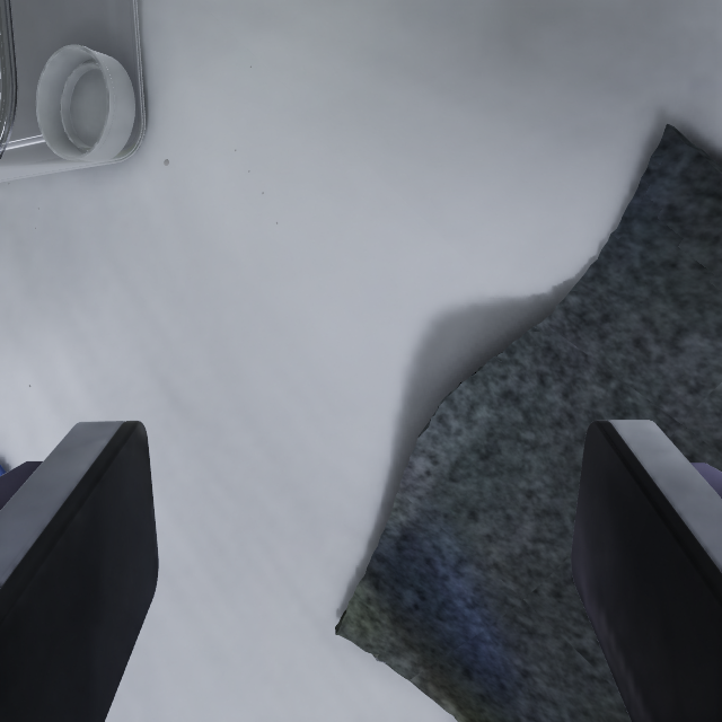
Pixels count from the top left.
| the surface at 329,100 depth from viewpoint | 174 mm |
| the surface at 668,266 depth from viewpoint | 139 mm |
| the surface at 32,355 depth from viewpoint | 243 mm |
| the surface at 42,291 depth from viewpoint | 236 mm |
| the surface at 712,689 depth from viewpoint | 51 mm |
